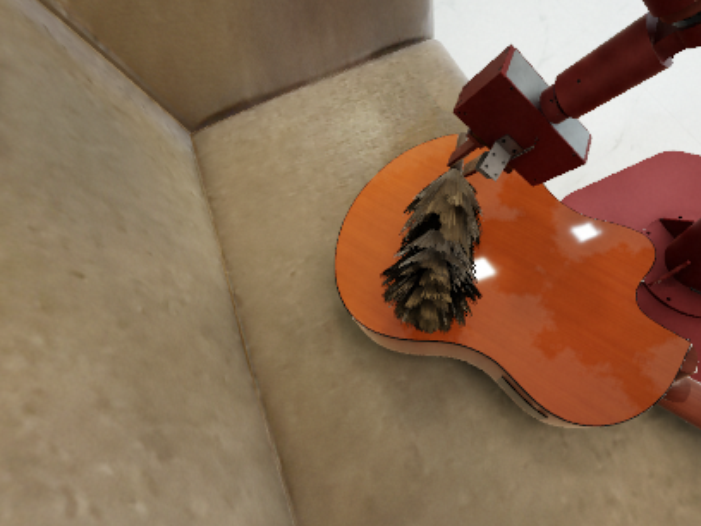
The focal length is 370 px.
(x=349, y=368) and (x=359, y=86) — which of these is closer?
(x=349, y=368)

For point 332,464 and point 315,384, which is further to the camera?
point 315,384

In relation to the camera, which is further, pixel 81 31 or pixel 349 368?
pixel 81 31

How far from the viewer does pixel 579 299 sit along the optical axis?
436 mm

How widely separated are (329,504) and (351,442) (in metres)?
0.084

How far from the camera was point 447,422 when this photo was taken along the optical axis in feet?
1.679

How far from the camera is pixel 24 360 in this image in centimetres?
35.7

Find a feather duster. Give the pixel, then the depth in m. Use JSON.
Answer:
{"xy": [432, 294], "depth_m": 0.356}

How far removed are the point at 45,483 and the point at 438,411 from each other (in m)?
0.419

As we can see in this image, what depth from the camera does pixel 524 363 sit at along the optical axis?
42.2 centimetres

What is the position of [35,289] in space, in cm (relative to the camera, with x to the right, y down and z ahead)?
(-27.8, 2.9, 40.0)

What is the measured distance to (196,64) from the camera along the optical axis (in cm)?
80.2

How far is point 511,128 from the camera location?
0.387 meters

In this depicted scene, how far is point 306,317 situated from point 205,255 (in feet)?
0.667

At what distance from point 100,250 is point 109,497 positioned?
0.273m

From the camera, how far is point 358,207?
579 mm

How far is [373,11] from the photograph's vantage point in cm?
80.4

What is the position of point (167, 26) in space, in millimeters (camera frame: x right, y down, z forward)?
(-292, -397, 740)
